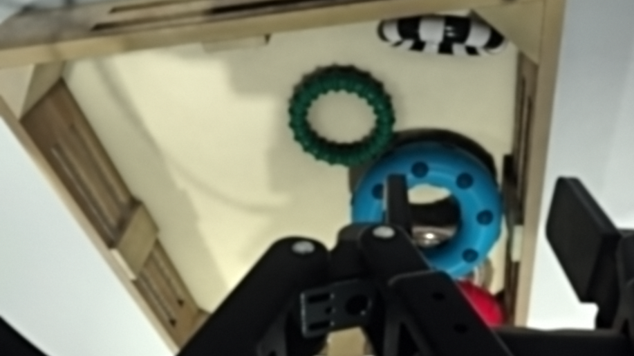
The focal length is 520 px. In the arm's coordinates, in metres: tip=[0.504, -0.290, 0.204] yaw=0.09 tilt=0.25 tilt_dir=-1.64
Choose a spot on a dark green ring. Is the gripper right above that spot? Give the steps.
Dark green ring: at (302, 101)
Spot straight below the gripper: (452, 20)
Gap right in the image ≈ -0.078 m
Gap up in the image ≈ -0.044 m
Image right, in the arm's axes = (cos(yaw), sin(yaw)) = (cos(0.09), sin(0.09)) = (0.996, 0.090)
Image up, in the arm's axes = (-sin(yaw), cos(yaw)) = (-0.090, 0.996)
Move = gap right × image right + gap up × image up = -0.078 × (0.996, 0.090) + (-0.044) × (-0.090, 0.996) = (-0.074, -0.051) m
Goal = tip + move = (0.504, -0.290) + (-0.074, -0.051) = (0.430, -0.341) m
Distance to move = √((-0.074)² + (-0.051)²) = 0.090 m
Lined up (within 0.02 m)? 0.090 ≥ 0.02, so no
